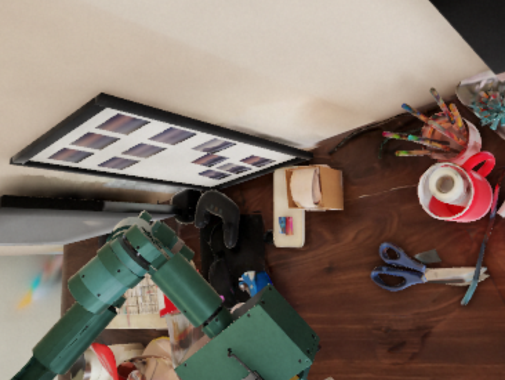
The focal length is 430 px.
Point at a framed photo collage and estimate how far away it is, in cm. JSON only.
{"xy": [102, 130], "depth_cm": 67.5}
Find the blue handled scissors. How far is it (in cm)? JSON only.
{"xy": [465, 274], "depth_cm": 66.4}
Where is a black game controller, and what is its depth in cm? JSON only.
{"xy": [213, 201], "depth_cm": 102.5}
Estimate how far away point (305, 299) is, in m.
0.861
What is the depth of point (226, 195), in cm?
106.2
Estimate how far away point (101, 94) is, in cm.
56.3
